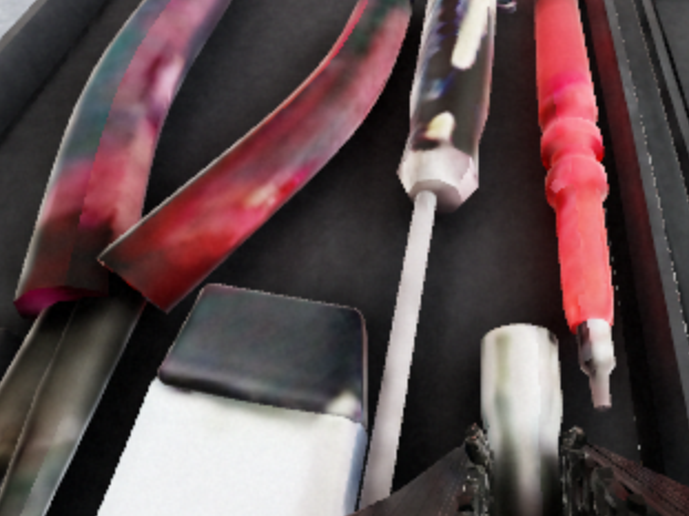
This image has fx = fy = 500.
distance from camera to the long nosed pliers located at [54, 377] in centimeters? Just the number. 10.6
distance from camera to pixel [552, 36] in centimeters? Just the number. 13.5
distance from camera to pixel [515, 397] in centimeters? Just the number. 7.9
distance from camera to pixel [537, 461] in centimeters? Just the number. 7.4
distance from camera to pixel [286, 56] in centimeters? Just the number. 16.9
